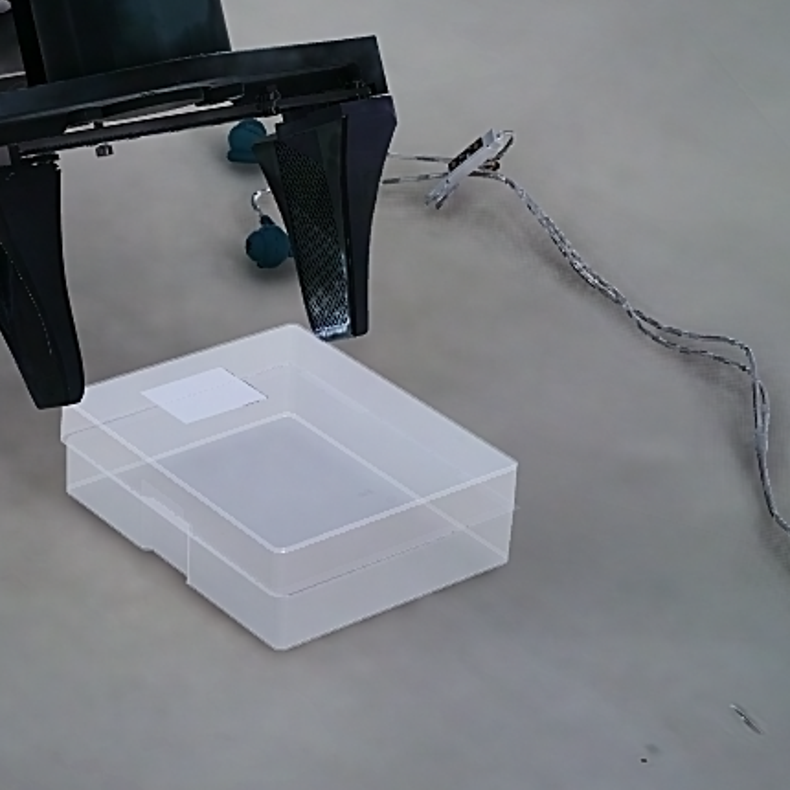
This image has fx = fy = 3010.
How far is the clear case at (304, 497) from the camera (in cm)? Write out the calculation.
Real span: about 12.1 cm
Edges: (112, 377), (446, 586)
Span in pixels = sqrt((446 - 112)^2 + (586 - 377)^2) = 394 px
Distance from the camera = focal length * real span / span in pixels = 3010 * 12.1 / 394 = 92.4 cm
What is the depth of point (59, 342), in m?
0.87
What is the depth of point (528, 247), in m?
1.09
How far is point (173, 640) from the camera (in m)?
0.85
